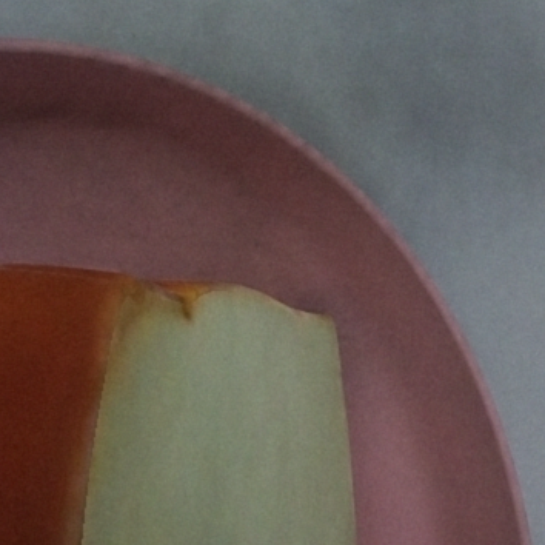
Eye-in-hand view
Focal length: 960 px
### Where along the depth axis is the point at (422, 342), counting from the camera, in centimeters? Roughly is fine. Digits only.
22

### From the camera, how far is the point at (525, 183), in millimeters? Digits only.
300

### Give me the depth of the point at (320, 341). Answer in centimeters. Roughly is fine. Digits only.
20

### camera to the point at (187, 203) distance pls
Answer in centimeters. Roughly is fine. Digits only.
21

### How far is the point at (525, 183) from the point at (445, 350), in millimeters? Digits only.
100

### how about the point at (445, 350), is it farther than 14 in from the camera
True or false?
false

